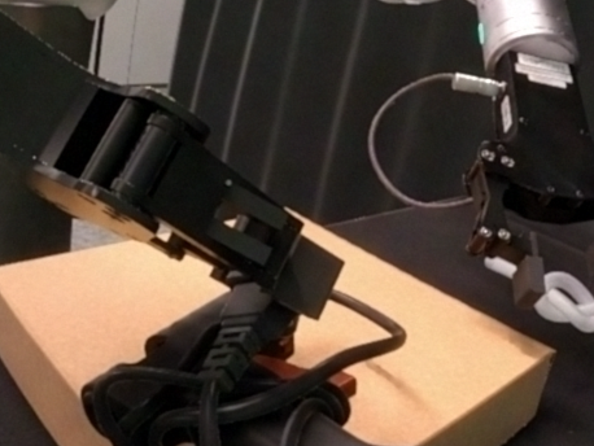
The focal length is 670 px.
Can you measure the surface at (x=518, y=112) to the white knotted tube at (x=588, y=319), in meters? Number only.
0.114
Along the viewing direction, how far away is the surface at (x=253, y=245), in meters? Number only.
0.147
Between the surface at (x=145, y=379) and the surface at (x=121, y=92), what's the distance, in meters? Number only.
0.072
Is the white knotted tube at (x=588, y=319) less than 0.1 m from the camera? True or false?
False
